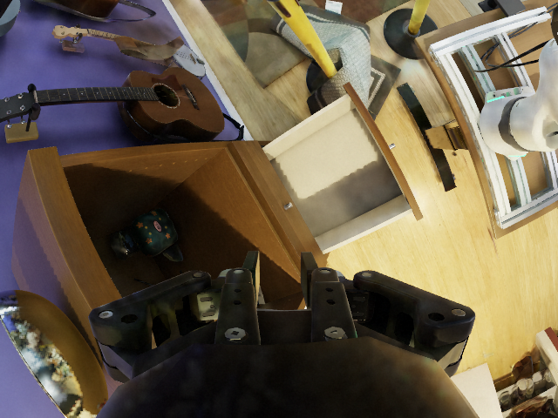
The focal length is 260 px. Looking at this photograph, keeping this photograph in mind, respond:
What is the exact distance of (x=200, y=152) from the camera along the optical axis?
1.483ft

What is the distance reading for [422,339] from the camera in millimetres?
67

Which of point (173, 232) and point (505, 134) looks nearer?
point (505, 134)

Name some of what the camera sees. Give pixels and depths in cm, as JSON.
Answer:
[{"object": "drawer", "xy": [259, 171], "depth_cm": 55.6}, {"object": "flowered container", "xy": [157, 232], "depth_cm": 55.3}, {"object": "metal bowl", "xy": [50, 339], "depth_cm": 13.9}, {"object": "acoustic guitar", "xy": [151, 99], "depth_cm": 72.9}]

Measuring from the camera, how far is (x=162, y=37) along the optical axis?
1.30m

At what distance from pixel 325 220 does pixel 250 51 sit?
130.3cm

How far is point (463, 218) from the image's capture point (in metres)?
1.31

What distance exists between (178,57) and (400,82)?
1223 mm

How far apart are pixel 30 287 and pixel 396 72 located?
1.68 m

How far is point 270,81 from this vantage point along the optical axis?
1.51 metres

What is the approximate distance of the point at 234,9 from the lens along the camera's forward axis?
56.99 inches

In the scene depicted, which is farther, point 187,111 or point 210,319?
point 187,111

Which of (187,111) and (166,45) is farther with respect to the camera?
(166,45)

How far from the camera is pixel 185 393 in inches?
0.77

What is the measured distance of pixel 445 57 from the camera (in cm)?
49.0

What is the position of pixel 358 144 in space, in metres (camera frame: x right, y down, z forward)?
(0.238, -0.194, 0.739)

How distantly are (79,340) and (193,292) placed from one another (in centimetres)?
19.2

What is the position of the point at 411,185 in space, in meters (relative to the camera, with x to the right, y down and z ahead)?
(0.776, -0.140, 1.388)
